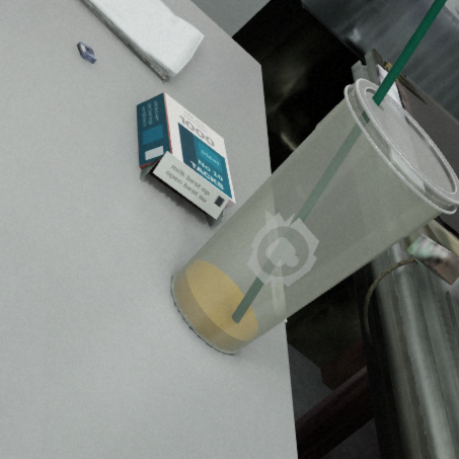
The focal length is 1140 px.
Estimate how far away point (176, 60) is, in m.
0.96
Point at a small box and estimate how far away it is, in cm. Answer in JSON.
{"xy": [206, 171], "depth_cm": 80.5}
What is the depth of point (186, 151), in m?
0.80
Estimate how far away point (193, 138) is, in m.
0.83
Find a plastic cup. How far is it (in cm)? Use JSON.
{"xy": [241, 298], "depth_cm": 66.9}
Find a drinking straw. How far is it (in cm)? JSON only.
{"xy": [431, 12], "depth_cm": 66.7}
